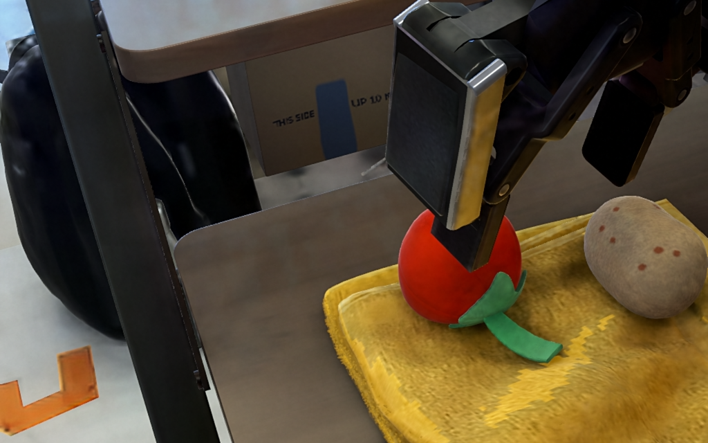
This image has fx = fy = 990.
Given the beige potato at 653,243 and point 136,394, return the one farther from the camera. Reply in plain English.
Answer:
Of the pair the beige potato at 653,243 and point 136,394, the one farther out is point 136,394.
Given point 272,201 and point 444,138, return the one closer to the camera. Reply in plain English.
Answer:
Checking point 272,201 against point 444,138, the one with less depth is point 444,138.
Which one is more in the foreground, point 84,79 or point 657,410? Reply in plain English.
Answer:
In the comparison between point 84,79 and point 657,410, the closer to the camera is point 657,410.
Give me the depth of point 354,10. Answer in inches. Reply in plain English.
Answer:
The depth of point 354,10 is 16.9 in.
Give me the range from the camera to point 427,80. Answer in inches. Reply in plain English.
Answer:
In this image, the depth of point 427,80 is roughly 10.0 in.
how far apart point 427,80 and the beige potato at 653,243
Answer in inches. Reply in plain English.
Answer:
The 3D distance between point 427,80 and the beige potato at 653,243 comes to 7.0 in.
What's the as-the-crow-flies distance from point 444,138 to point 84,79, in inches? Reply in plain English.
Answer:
The 3D distance between point 444,138 and point 84,79 comes to 11.3 in.
